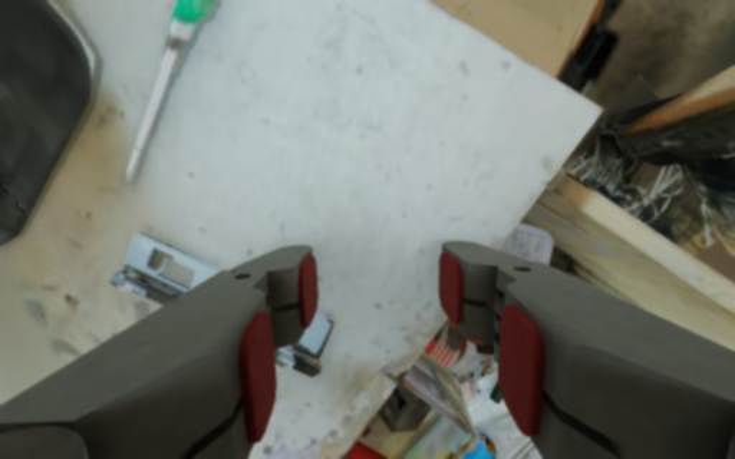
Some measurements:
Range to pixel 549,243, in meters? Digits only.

0.265

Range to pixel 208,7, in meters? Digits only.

0.170

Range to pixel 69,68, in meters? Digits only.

0.183

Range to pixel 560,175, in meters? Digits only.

0.172

